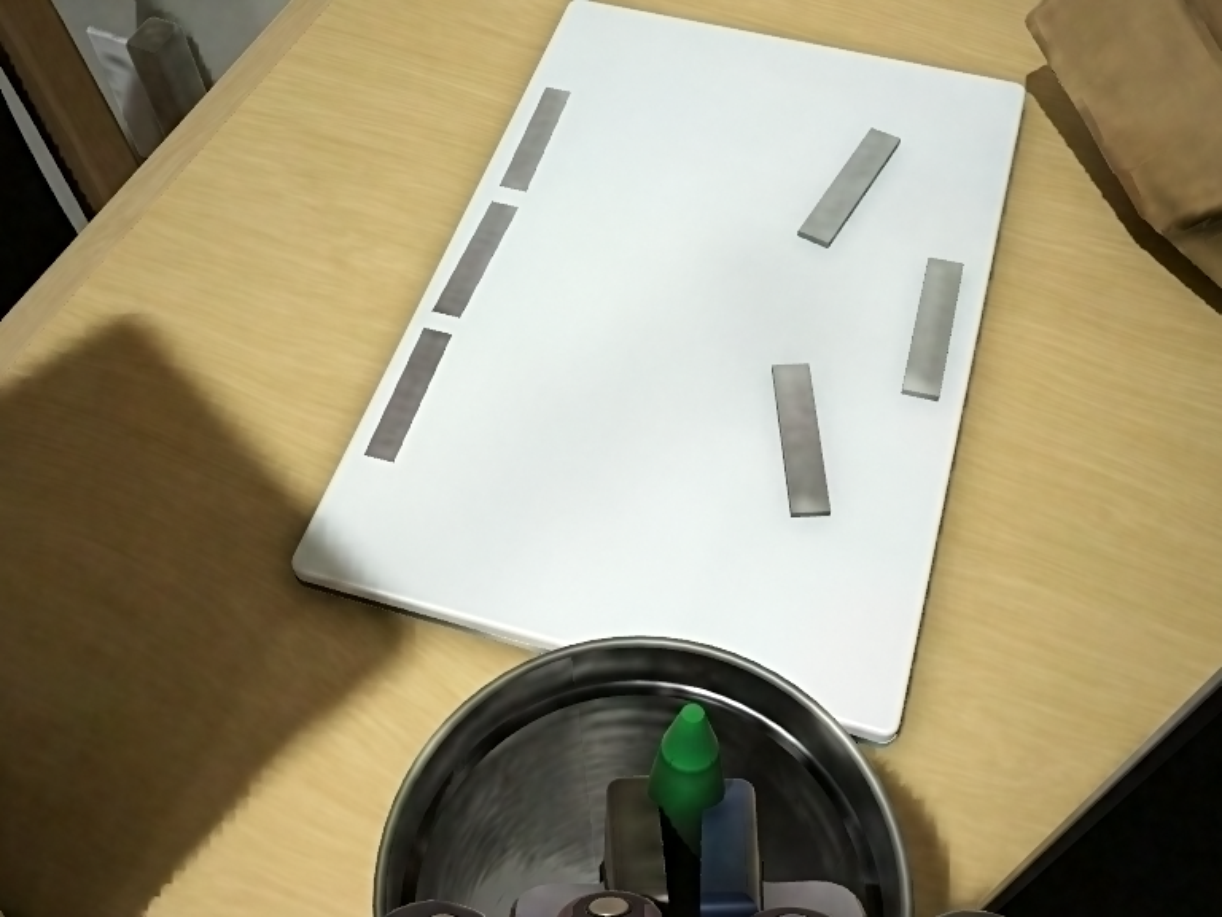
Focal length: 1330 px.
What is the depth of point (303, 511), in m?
0.45
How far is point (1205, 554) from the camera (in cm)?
44.1
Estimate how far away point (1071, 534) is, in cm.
44.6
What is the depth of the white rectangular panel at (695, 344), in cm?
48.4
